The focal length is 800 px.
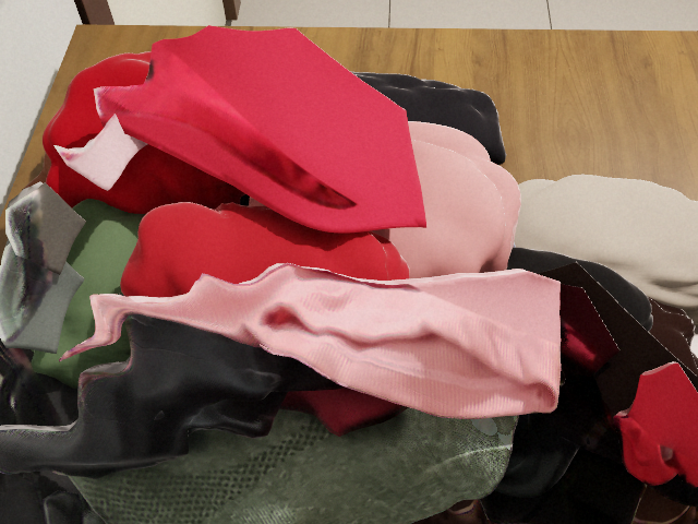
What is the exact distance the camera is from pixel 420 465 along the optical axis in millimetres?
464

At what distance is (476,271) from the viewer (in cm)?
61.3

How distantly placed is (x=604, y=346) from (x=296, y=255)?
21.6cm

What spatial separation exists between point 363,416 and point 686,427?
201mm

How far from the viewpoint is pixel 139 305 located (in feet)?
1.476

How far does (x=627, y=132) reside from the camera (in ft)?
2.941

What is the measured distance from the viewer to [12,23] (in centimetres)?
95.6

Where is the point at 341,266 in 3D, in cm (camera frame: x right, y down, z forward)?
(-0.5, 0.3, 52.4)

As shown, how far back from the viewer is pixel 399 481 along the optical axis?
46.9 cm

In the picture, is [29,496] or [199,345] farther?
[29,496]

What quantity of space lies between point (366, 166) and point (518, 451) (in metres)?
0.228

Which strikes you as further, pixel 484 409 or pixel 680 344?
pixel 680 344

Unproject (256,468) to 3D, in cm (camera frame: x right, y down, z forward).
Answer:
(-5.5, 12.3, 47.4)

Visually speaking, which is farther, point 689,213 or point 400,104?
point 400,104

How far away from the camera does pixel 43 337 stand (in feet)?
1.776

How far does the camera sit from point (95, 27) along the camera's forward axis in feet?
3.390

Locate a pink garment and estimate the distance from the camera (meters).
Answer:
(495,342), 0.476 meters

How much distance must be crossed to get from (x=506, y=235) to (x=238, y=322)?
284 millimetres
